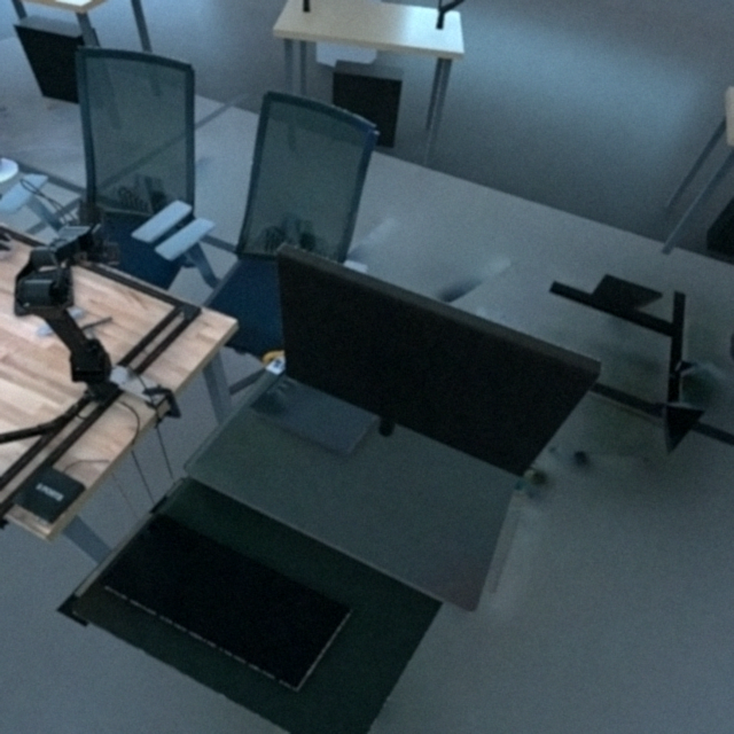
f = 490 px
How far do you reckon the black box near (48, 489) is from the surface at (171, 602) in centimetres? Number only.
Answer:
44.0
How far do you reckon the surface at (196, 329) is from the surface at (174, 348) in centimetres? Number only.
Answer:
9.1
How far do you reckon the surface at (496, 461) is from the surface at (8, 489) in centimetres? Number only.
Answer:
112.2
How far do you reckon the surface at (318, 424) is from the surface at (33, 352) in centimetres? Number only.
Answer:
90.0
